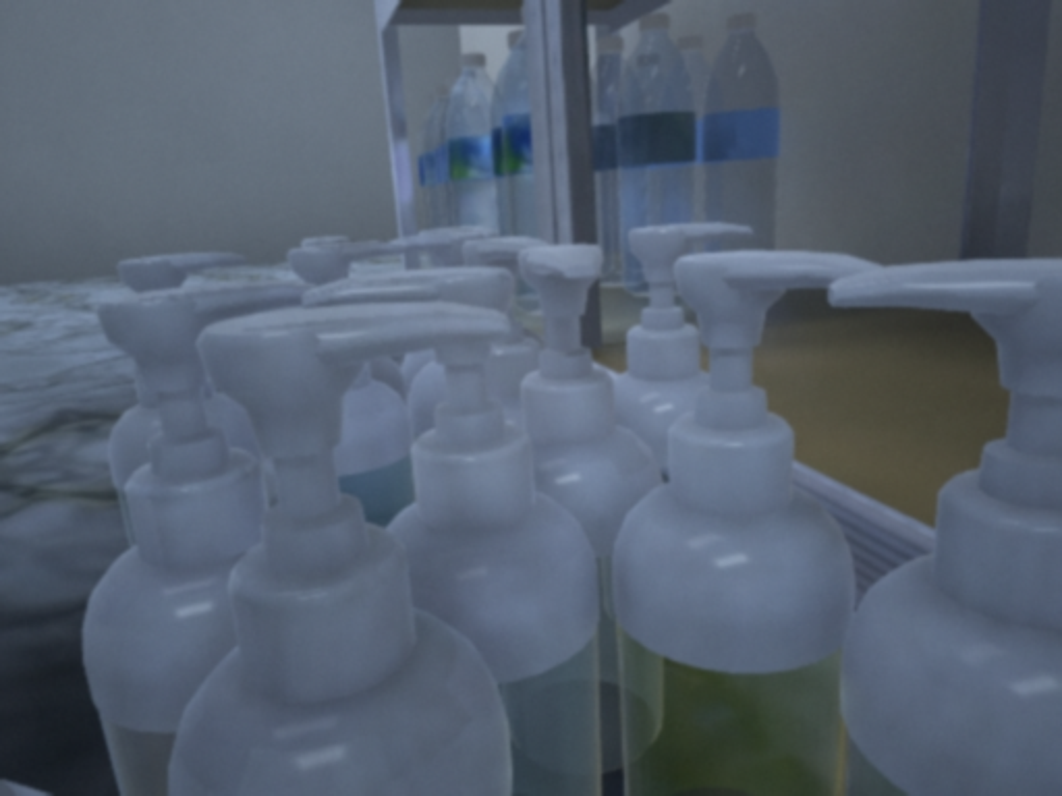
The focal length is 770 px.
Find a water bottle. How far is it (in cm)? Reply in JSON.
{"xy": [648, 160], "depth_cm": 76.4}
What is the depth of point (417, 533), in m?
0.166
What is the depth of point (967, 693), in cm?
11.5
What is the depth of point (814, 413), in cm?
38.4
